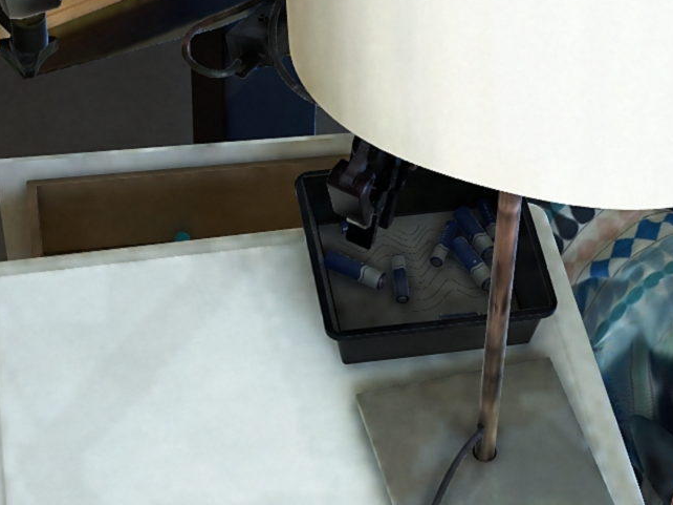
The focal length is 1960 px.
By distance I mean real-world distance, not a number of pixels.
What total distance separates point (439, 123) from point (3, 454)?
515mm

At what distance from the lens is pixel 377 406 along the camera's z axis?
1406mm

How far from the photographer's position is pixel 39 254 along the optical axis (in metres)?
1.640

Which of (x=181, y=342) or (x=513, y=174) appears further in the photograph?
(x=181, y=342)

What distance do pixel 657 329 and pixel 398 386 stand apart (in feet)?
0.716

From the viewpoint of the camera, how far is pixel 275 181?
5.699ft

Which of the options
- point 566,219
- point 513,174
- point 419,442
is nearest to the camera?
point 513,174

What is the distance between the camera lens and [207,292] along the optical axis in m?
1.497

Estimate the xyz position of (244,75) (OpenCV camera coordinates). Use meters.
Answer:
(-0.061, -0.118, 1.311)

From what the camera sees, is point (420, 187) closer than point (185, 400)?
No

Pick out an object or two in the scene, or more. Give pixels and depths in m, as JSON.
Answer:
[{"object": "large battery", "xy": [374, 277], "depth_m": 1.485}]

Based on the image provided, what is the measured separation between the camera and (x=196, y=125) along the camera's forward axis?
79.44 inches

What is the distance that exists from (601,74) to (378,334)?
1.583 ft

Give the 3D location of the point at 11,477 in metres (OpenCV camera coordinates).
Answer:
(-0.227, 0.157, 1.378)

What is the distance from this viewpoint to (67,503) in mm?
1363

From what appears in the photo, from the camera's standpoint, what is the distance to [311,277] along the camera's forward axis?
1.509 m

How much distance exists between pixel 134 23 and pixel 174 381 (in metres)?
0.455

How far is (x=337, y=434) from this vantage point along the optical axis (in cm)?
140.8
